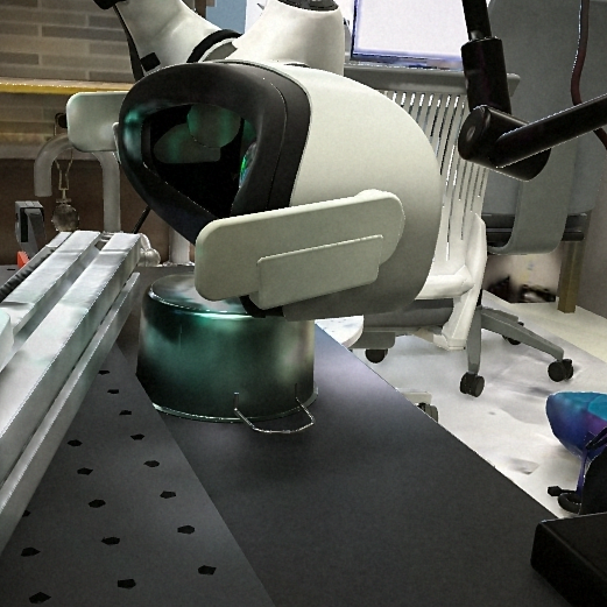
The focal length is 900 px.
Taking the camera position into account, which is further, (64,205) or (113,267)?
(64,205)

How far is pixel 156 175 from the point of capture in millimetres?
477

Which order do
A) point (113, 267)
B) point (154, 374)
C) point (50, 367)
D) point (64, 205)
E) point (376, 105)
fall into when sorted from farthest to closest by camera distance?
point (64, 205) → point (113, 267) → point (154, 374) → point (376, 105) → point (50, 367)

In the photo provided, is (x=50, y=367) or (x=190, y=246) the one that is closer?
(x=50, y=367)

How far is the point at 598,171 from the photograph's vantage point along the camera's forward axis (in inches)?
94.07

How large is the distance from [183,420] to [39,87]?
0.68m

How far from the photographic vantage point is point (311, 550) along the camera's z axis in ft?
1.03

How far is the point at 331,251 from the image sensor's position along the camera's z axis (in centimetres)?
33.4

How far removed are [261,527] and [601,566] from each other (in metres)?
0.12

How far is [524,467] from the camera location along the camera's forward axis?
201.0 centimetres

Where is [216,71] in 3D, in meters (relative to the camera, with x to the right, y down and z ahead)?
(-0.040, -0.106, 0.412)

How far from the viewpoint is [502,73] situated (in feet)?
1.75

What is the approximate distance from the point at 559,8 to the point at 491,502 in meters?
1.94

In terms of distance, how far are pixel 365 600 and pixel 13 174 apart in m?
0.98

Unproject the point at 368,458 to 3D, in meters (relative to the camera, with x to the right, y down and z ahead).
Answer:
(0.029, 0.068, 0.390)

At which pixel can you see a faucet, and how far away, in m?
(111, 218), 1.070 m

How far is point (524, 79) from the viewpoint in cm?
217.5

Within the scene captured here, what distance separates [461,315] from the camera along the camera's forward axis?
65.05 inches
